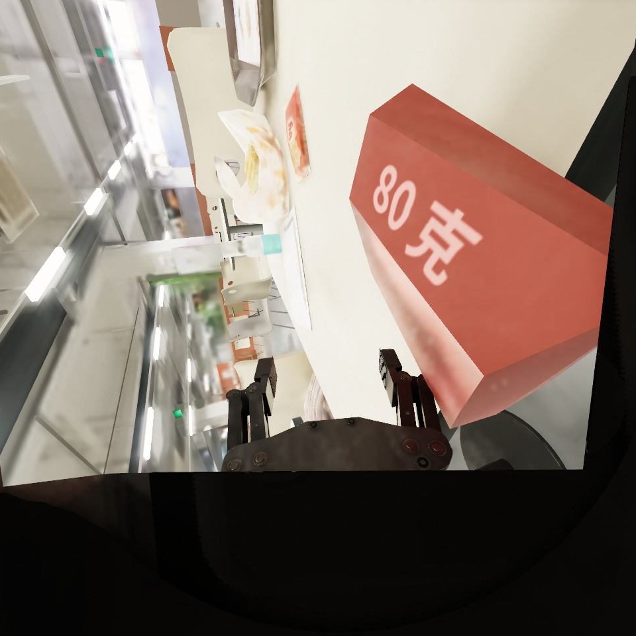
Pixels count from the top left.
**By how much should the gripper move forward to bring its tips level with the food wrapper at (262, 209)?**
30.9 cm

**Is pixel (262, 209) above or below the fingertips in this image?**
above

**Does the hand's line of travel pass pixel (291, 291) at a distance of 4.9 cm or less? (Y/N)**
N

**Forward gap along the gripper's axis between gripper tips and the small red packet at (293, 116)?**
24.6 cm

